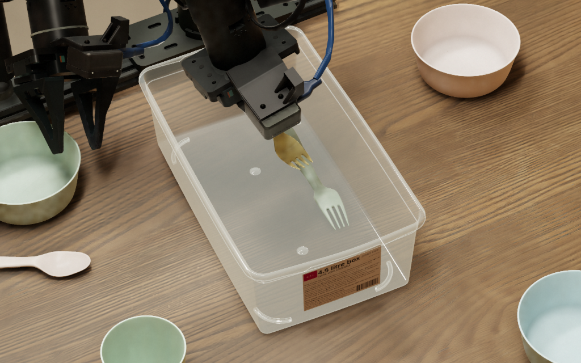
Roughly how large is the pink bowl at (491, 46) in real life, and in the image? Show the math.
Real size ≈ 11.5 cm
Opposite edges: (414, 50), (519, 50)
Size in the image = 519 - 414 = 105 px
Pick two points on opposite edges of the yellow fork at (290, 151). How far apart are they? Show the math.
Real size ≈ 2.5 cm
Opposite edges: (281, 159), (300, 144)
Size in the image = √((300 - 281)² + (159 - 144)²) = 24 px
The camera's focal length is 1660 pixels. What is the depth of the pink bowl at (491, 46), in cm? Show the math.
Distance from the camera = focal length · real size / size in the image = 1660 · 11.5 / 105 = 181.8 cm
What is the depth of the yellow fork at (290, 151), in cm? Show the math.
Distance from the camera = focal length · real size / size in the image = 1660 · 2.5 / 24 = 172.9 cm
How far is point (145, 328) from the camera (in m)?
1.503
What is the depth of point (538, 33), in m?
1.877
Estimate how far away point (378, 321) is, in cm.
159.4
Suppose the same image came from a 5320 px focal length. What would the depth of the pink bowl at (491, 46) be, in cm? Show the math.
Distance from the camera = focal length · real size / size in the image = 5320 · 11.5 / 105 = 582.7 cm
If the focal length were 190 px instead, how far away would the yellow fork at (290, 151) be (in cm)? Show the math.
Distance from the camera = focal length · real size / size in the image = 190 · 2.5 / 24 = 19.8 cm
